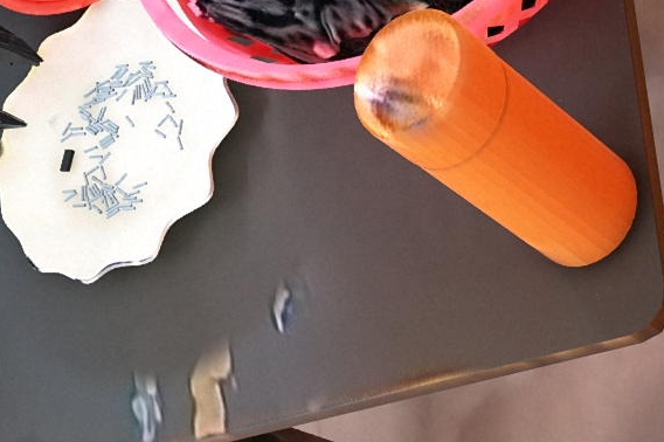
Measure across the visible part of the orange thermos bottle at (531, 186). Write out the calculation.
Physical size ≈ 6.4 cm
Opposite edges: (503, 226), (578, 122)
Size in the image = sqrt((578 - 503)^2 + (226 - 122)^2) = 128 px
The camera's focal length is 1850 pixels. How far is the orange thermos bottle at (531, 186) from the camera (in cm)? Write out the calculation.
Distance = focal length * physical size / size in the image = 1850 * 6.4 / 128 = 92.5 cm
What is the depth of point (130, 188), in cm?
117.2
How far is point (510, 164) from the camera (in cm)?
87.8
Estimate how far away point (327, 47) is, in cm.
103.6
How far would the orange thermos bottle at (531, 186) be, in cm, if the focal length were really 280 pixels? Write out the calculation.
Distance = focal length * physical size / size in the image = 280 * 6.4 / 128 = 14.0 cm
